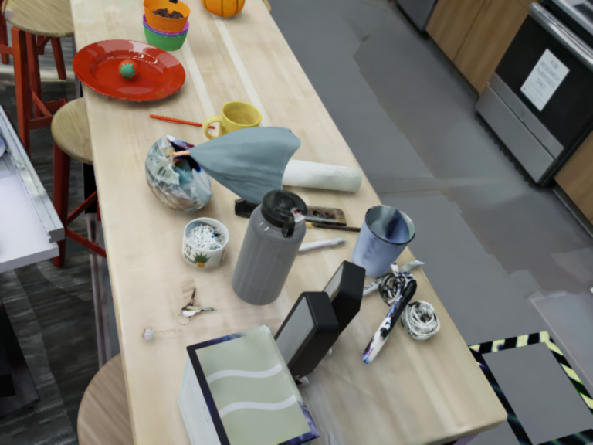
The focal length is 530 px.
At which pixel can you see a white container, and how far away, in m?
(197, 249), 0.910 m

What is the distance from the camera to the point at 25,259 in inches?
43.16

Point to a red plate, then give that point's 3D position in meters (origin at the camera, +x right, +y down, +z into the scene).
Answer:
(95, 73), at (-0.479, -0.356, 1.267)

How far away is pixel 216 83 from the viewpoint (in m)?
1.371

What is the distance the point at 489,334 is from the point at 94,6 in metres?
1.977

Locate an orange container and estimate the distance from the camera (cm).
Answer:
[151, 19], 135.3 cm

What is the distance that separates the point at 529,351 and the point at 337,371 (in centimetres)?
176.6

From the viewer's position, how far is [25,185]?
1175 millimetres

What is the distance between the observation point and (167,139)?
985 mm

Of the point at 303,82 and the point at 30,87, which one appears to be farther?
the point at 30,87

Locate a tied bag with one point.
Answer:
(250, 177)

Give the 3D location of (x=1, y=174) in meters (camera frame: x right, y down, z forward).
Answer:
(-0.665, -0.109, 1.202)

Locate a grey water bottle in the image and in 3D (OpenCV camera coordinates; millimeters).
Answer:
(258, 253), at (-60, 49, 838)

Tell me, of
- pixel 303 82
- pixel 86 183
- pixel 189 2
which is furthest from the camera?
pixel 86 183

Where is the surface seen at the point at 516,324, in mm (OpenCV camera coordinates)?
(1003, 465, 2421)

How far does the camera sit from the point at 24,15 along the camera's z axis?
192.4cm

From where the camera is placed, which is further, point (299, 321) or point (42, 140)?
point (42, 140)

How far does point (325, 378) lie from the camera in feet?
2.838

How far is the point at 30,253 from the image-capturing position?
1097 millimetres

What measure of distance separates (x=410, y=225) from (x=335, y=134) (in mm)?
425

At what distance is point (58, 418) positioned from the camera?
1.640m

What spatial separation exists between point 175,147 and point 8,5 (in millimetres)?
1436
